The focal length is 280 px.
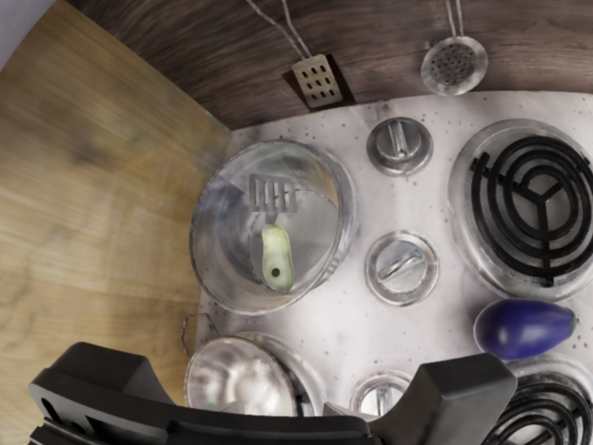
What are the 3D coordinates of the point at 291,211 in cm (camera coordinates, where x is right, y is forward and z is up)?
(-0.3, 18.4, 0.7)

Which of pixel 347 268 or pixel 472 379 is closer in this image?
pixel 472 379

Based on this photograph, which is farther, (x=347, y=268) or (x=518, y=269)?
(x=347, y=268)

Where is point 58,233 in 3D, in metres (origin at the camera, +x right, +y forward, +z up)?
(-0.152, 0.137, -0.007)

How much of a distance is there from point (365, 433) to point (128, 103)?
241 millimetres

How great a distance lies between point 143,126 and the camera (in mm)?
198

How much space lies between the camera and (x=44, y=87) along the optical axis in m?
0.119

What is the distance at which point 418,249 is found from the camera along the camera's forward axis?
16.6cm

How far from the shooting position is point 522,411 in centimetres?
10.1

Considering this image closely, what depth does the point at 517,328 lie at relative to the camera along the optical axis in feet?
0.352

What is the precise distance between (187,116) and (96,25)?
0.123 metres

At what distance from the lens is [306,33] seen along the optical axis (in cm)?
16.7

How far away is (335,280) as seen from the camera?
0.656ft

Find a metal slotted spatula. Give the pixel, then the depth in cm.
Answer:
(308, 92), 21.2 cm

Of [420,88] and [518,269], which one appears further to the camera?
[420,88]

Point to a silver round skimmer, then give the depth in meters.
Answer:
[467,84], 0.168 meters

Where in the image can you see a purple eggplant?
(503, 324)

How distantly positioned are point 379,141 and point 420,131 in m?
0.034

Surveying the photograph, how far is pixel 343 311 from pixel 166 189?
17.2 cm

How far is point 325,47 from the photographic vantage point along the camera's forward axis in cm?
17.8
